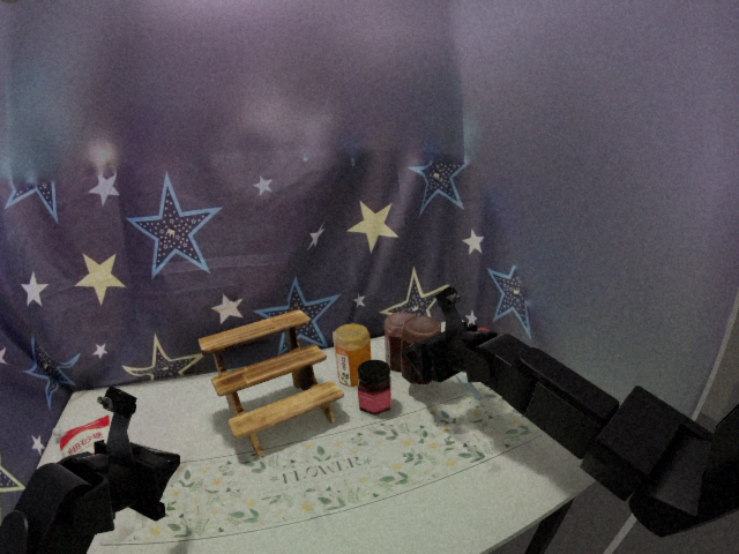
For this image, determine the depth of the small jar near x=367, y=397. (in inches)
24.1 inches

From the camera, how far is the wooden tiered shelf near x=261, y=420 (inches)?
21.4 inches

Quick one: depth of the surface at x=610, y=429 (inches)?
12.7 inches

i need the depth for the surface at x=71, y=294
(in inches)
23.4 inches

Please compare the surface at x=151, y=485 and the surface at x=225, y=386 and say which is nearer to the camera.
the surface at x=151, y=485

Depth check: which is nearer the camera, the surface at x=654, y=29 or the surface at x=278, y=372?
the surface at x=654, y=29

Please verify whether the lens is less than 22 inches from the surface at x=500, y=231. Yes or no?
no

Estimate how far the wooden tiered shelf near x=261, y=420 lies from the small jar near x=367, y=397 in the physical scene. (in inches)
7.2 inches

